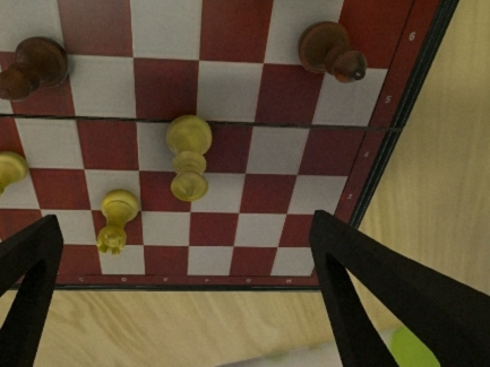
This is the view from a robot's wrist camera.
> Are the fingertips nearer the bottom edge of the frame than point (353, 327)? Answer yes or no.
no
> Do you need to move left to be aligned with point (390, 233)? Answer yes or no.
no
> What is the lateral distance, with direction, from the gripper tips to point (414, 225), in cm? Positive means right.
+19.3
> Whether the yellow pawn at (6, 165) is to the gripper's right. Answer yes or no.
no
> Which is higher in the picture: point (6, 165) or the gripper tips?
point (6, 165)
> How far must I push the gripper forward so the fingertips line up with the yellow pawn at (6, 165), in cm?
8.1
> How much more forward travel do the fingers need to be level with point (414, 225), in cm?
12.0
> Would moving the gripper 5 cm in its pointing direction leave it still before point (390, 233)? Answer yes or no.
yes
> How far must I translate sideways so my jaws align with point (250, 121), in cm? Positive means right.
+3.7
